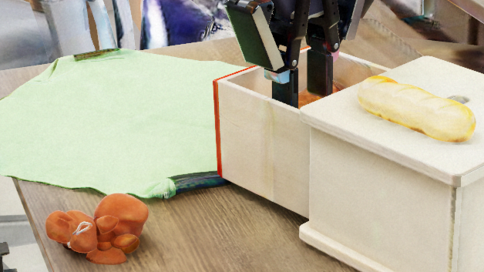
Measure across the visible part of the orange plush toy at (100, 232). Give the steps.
Real size ≈ 4.4 cm
Opposite edges: (94, 210), (110, 265)
Size in the image = √((110 − 94)² + (265 − 210)²) = 57 px
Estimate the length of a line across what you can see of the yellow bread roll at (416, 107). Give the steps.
Real size ≈ 3.0 cm
Opposite edges: (409, 128), (423, 90)
Size in the image = √((423 − 409)² + (128 − 90)²) = 40 px
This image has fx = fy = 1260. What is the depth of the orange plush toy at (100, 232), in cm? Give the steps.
Distance = focal length × real size ÷ size in the image = 1260 × 4.4 ÷ 57 = 97.3 cm
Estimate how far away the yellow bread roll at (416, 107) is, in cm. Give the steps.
Distance = focal length × real size ÷ size in the image = 1260 × 3.0 ÷ 40 = 94.5 cm
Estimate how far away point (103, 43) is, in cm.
208.1
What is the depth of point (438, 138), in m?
0.86
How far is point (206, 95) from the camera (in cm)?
122.8
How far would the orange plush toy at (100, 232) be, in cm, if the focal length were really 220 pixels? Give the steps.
Distance = focal length × real size ÷ size in the image = 220 × 4.4 ÷ 57 = 17.0 cm
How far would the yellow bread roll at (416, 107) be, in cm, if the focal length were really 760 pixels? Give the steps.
Distance = focal length × real size ÷ size in the image = 760 × 3.0 ÷ 40 = 57.0 cm
